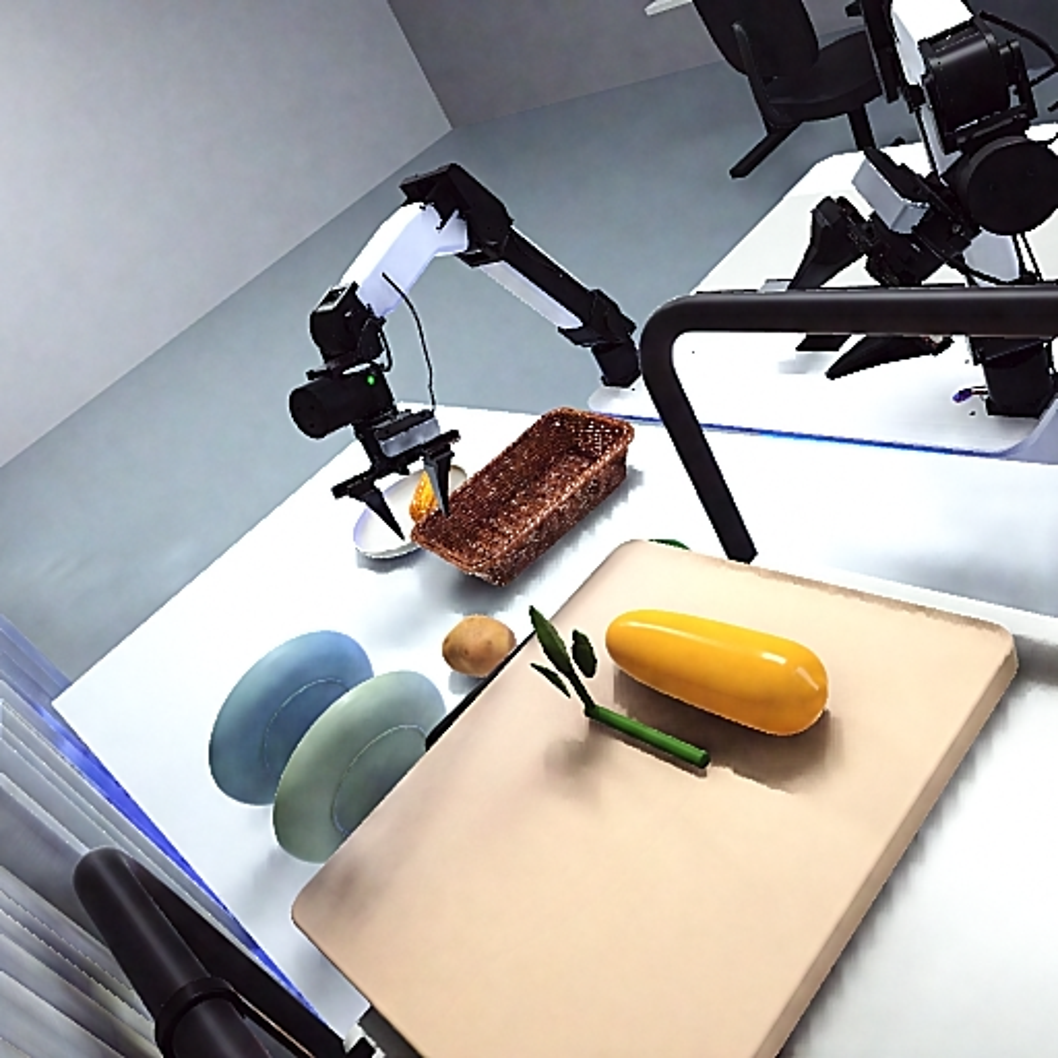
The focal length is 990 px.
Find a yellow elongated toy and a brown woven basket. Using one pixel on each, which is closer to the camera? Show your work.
Yellow elongated toy: pixel (726, 656), depth: about 41.3 cm
Brown woven basket: pixel (507, 517), depth: about 130.1 cm
Compare the depths: 41.3 < 130.1
Closer to the camera: yellow elongated toy
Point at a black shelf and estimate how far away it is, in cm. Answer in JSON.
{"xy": [158, 961], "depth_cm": 30.8}
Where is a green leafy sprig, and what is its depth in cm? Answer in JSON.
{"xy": [552, 654], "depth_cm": 46.3}
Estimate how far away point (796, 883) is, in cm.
36.5
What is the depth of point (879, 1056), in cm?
32.4
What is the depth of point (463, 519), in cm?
131.4
